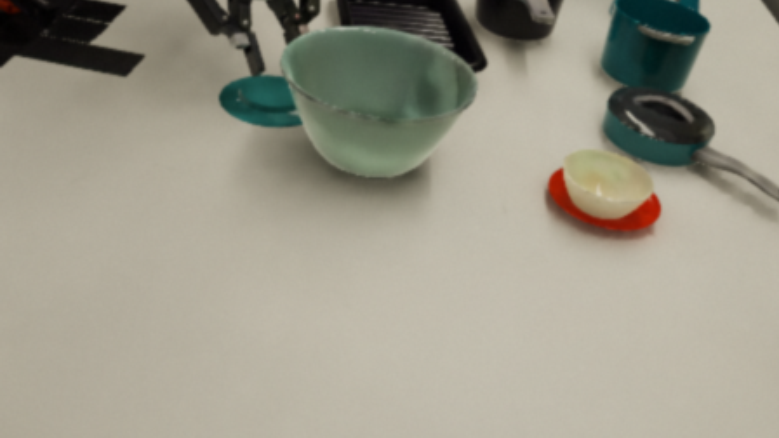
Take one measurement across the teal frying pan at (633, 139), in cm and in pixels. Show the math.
Real span ~ 17.8 cm
Opposite edges: (601, 122), (775, 183)
Apparent span = sqrt((775 - 601)**2 + (183 - 122)**2) = 184 px
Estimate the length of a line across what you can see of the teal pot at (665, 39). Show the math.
Real span ~ 10.6 cm
Opposite edges: (608, 28), (696, 57)
Apparent span = sqrt((696 - 608)**2 + (57 - 28)**2) = 93 px
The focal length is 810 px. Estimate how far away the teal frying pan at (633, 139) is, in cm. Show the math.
Distance = focal length * real span / apparent span = 810 * 17.8 / 184 = 78.4 cm
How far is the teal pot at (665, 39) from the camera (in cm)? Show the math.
Distance = focal length * real span / apparent span = 810 * 10.6 / 93 = 92.3 cm
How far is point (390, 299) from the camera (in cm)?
59.0
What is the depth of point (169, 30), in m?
0.875
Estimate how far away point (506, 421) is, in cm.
51.7
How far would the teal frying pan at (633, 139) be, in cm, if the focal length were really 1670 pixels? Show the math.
Distance = focal length * real span / apparent span = 1670 * 17.8 / 184 = 161.6 cm
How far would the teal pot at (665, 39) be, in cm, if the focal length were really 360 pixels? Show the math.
Distance = focal length * real span / apparent span = 360 * 10.6 / 93 = 41.0 cm
